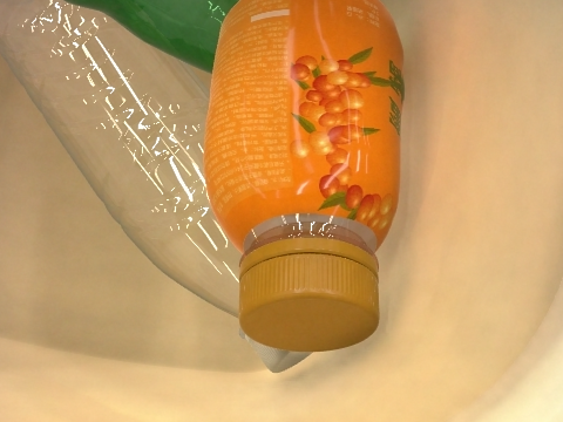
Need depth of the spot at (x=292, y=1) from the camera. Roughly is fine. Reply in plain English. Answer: Close to 24 cm.
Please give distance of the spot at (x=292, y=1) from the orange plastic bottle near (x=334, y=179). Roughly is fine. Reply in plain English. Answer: Roughly 7 cm.
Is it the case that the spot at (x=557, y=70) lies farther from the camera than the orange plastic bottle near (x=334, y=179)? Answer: no
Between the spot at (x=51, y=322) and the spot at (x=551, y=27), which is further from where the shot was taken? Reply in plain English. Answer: The spot at (x=51, y=322) is farther.
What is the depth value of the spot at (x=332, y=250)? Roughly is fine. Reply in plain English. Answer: The depth is 20 cm.
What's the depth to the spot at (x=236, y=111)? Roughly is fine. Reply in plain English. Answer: The depth is 23 cm.
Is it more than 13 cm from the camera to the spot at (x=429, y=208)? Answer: yes
